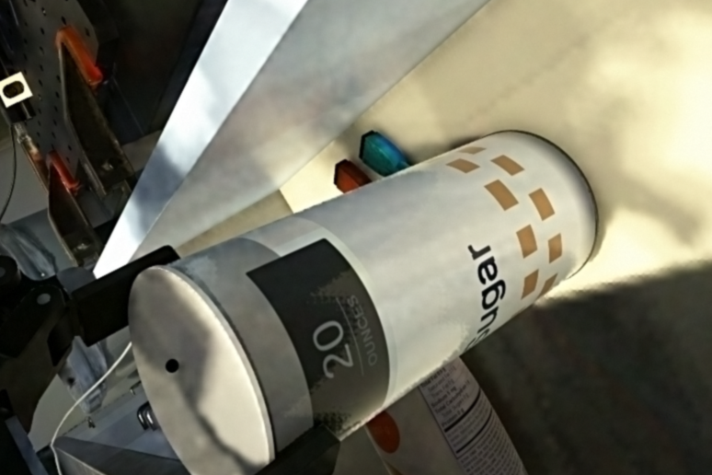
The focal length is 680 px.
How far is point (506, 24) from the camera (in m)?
0.289
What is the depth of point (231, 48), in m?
0.183
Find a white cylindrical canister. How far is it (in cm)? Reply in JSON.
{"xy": [322, 331], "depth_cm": 19.1}
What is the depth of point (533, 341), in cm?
36.1
